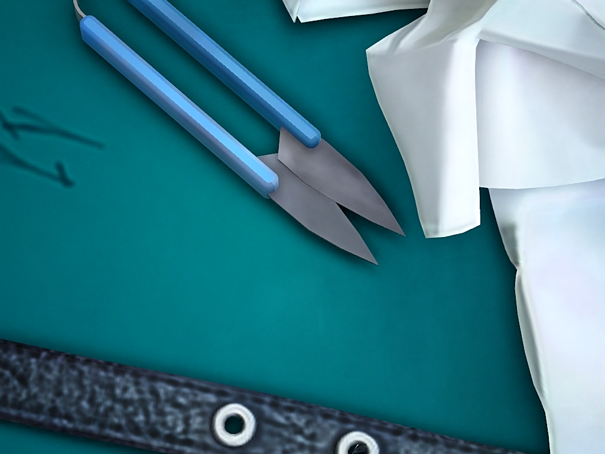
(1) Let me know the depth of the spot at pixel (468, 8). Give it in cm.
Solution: 59.6
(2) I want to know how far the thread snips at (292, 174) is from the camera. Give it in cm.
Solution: 60.8
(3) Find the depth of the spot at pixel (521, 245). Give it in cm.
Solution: 59.2
